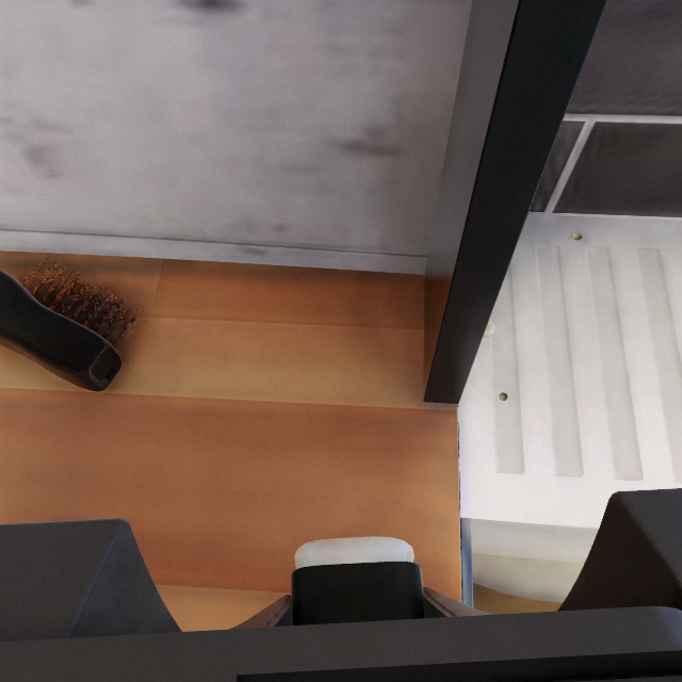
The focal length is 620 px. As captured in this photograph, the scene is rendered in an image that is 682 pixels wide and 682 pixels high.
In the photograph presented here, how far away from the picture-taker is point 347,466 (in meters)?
0.206

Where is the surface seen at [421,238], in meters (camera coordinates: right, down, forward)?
(0.028, -0.036, 0.215)

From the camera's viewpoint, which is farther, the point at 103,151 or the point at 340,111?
the point at 103,151

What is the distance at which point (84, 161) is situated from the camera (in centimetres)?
19.3

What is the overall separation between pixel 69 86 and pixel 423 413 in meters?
0.145

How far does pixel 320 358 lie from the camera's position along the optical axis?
222mm

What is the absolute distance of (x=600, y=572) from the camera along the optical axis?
0.169ft

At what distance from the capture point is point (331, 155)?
0.595 feet

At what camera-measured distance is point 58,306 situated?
0.765 feet

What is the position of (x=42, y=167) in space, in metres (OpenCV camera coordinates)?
(-0.095, -0.055, 0.197)

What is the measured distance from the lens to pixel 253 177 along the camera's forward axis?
0.634 ft

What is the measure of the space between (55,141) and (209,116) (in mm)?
51

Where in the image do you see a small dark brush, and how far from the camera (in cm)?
(37, 336), 20.0 cm

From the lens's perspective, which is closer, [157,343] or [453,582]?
[453,582]

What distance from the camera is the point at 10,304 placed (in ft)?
0.672

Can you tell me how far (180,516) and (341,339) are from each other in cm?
8.1

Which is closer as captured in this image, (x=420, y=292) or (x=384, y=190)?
(x=384, y=190)

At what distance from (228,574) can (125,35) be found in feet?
0.501
